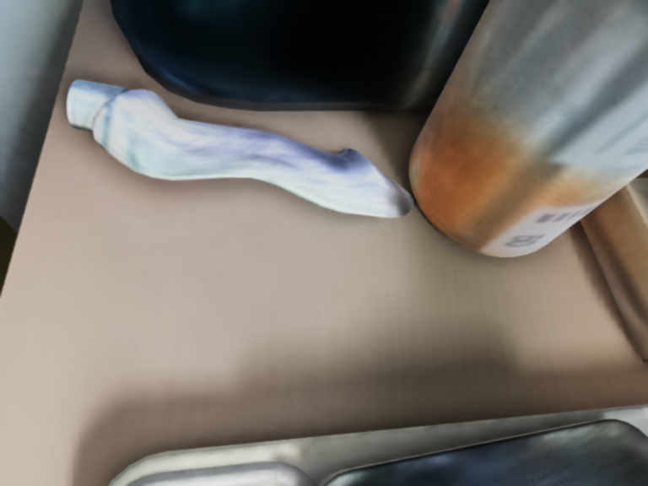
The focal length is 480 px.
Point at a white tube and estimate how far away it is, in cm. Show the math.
Pixel: (349, 178)
Endpoints: (92, 117), (410, 209)
Size in the image = √((410 - 92)² + (209 - 117)²) = 331 px
Physical size ≈ 9.0 cm
Depth = focal length × physical size / size in the image = 480 × 9.0 / 331 = 13.1 cm
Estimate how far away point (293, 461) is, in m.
0.098
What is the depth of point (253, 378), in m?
0.119
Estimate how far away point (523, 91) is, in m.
0.095
